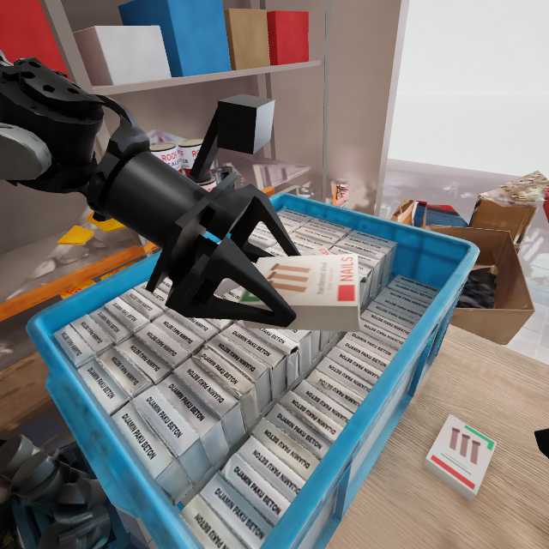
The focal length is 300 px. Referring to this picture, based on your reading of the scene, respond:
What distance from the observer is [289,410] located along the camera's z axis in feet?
1.275

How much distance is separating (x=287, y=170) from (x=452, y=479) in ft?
5.756

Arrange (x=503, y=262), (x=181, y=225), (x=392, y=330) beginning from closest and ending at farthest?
(x=181, y=225) < (x=392, y=330) < (x=503, y=262)

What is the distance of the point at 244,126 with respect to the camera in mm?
167

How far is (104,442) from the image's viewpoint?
0.272m

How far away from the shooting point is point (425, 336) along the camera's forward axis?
346 millimetres

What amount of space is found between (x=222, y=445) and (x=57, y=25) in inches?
41.12

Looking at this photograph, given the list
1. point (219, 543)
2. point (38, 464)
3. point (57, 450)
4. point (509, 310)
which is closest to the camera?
point (219, 543)

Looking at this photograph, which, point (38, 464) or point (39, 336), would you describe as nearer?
point (39, 336)

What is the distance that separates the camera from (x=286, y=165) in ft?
6.515

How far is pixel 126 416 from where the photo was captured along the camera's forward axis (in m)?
0.327

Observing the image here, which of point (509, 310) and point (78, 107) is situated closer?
point (78, 107)

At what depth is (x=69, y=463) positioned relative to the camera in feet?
3.508

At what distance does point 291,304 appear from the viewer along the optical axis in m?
0.217

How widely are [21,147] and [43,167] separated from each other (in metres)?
0.015

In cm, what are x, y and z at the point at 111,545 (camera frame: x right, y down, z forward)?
(-44.1, 73.4, 82.3)

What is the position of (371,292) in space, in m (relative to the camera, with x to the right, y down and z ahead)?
(0.173, 0.032, 0.544)

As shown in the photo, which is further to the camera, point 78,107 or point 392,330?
point 392,330

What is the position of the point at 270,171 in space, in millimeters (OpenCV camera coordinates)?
(-24, -649, 1907)

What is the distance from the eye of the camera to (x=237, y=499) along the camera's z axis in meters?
0.315

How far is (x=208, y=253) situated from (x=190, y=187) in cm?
5.4

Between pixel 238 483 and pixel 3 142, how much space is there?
1.169 ft

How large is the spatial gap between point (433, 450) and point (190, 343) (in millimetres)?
388
